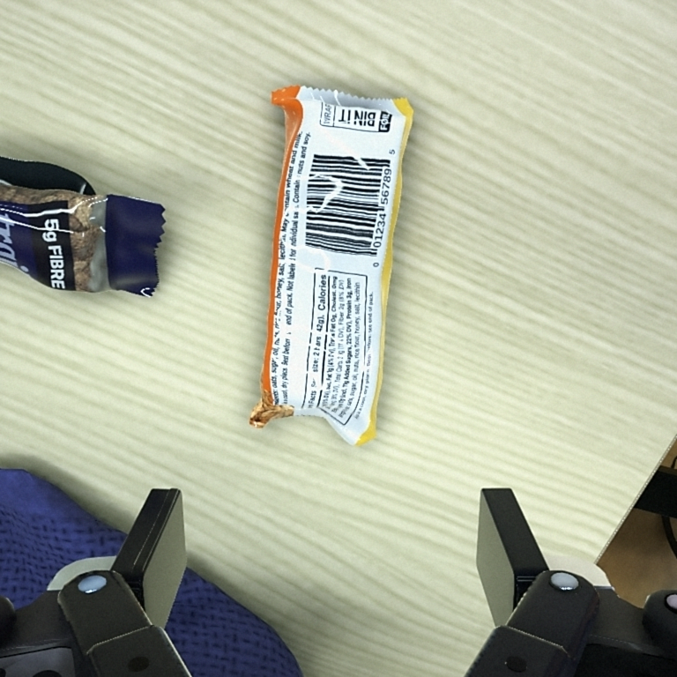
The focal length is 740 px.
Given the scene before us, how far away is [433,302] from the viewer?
27.5 centimetres

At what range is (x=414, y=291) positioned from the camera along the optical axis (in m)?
0.27

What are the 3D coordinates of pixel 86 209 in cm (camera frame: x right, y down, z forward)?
(-8.1, -4.1, 23.8)

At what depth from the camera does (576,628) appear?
12.1 centimetres

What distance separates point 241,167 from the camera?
260 millimetres

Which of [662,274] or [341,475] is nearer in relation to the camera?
[662,274]

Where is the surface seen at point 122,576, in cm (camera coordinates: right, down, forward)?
(-4.0, 4.4, 13.6)

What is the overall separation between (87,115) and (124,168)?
0.02 m

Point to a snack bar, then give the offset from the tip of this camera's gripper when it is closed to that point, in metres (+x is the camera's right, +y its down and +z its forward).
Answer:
[115,255], offset (-0.073, -0.071, 0.064)

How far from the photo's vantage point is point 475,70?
251 mm

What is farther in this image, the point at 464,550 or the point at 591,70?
the point at 464,550

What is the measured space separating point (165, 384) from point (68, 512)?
6.1 centimetres

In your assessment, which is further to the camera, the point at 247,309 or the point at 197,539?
the point at 197,539

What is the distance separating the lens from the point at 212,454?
292 mm

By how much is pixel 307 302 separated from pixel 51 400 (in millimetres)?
112

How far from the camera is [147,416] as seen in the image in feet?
0.94

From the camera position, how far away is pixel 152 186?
261 mm
